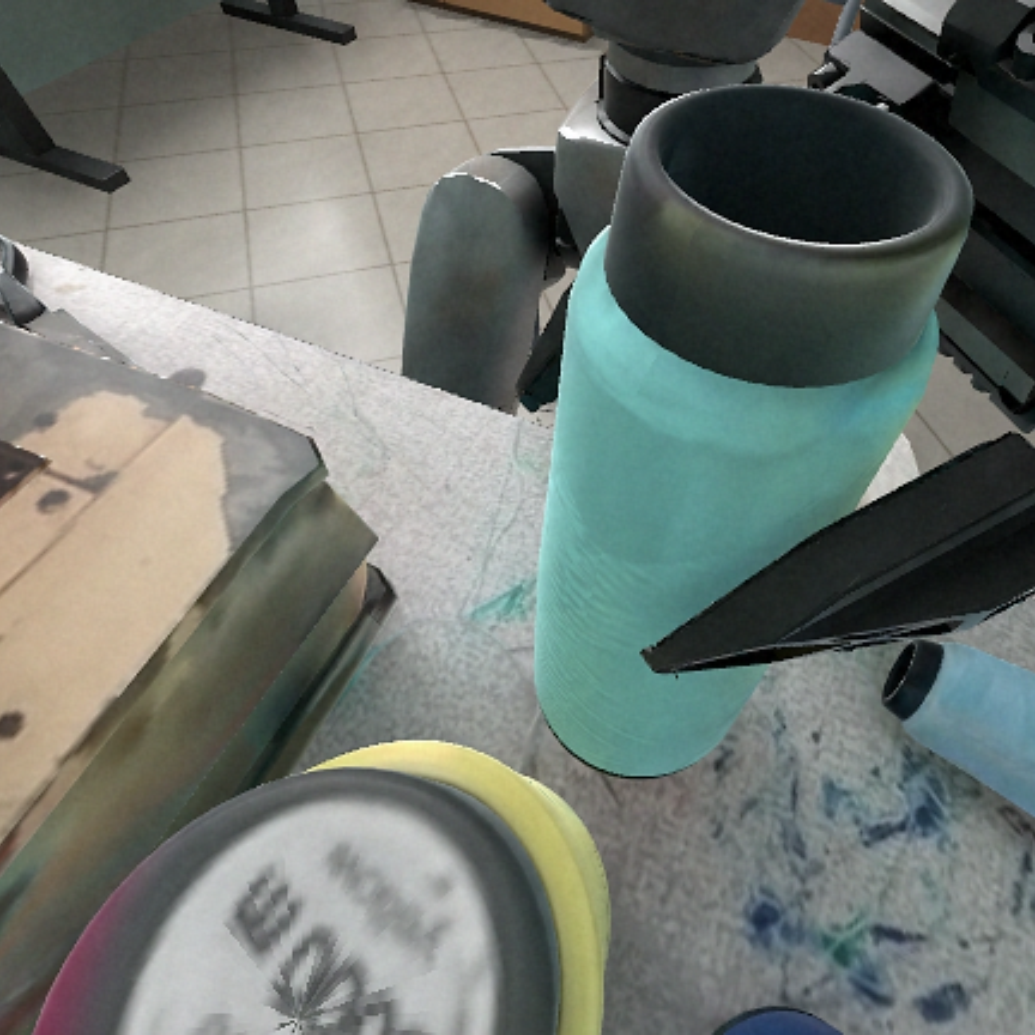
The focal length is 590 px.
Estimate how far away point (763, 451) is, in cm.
6.3
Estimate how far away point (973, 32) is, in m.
0.07
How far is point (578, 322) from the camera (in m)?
0.07
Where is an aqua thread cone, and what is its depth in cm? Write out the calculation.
Location: (684, 492)
Opposite edges: (561, 368), (866, 491)
Span in the image = sqrt((866 - 561)^2 + (491 - 368)^2) = 329 px
Physical span ≈ 4.2 cm
Distance from the camera = focal length * physical span / span in the image = 590 * 4.2 / 329 = 7.5 cm
